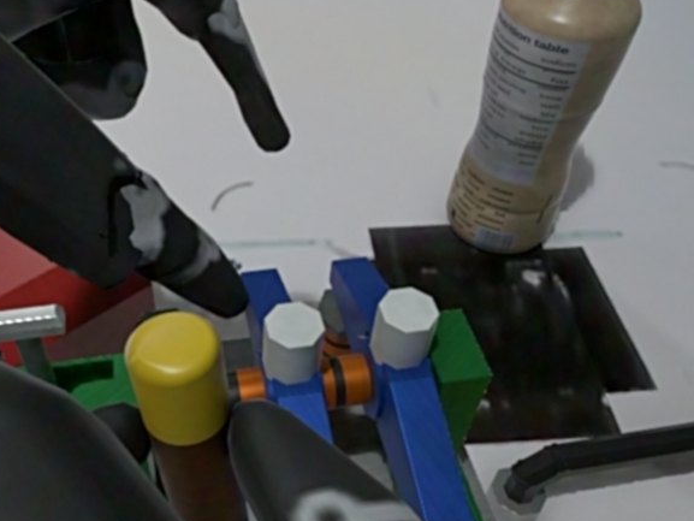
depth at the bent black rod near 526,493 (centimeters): 32.9
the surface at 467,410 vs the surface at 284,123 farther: surface at 284,123
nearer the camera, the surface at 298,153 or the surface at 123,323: surface at 123,323
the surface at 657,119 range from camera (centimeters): 58.7
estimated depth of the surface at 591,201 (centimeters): 51.4
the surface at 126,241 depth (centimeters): 14.9
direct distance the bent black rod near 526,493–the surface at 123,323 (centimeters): 20.0
